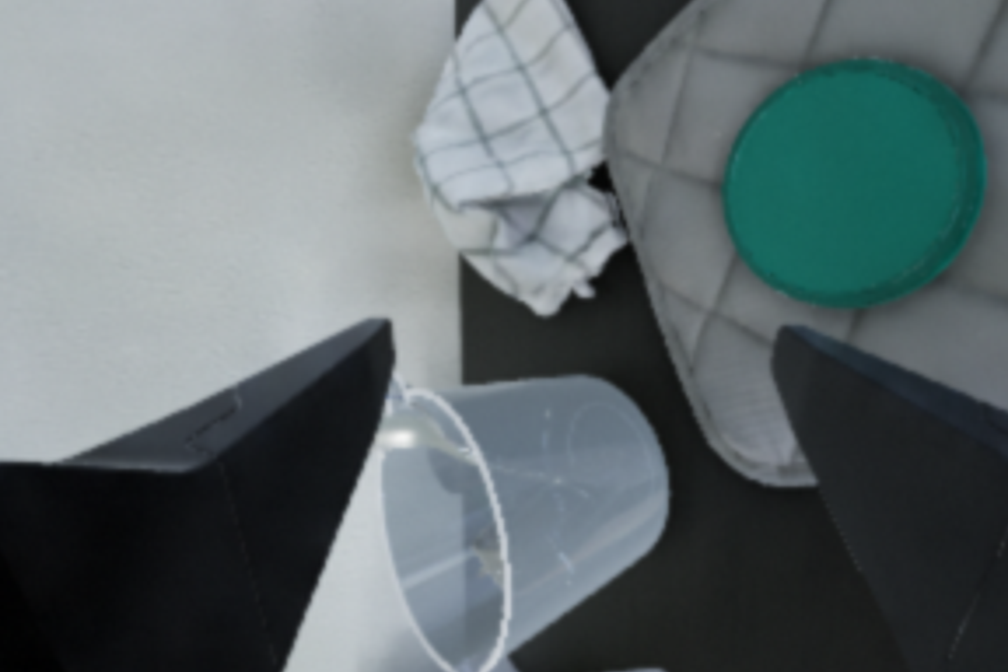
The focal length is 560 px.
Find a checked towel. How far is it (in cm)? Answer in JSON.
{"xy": [537, 201], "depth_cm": 31.8}
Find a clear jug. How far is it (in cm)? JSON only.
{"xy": [586, 505], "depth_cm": 24.6}
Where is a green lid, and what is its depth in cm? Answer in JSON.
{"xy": [908, 169], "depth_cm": 17.9}
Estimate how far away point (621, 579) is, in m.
0.336
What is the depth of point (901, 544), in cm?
7.5
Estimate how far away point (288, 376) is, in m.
0.079
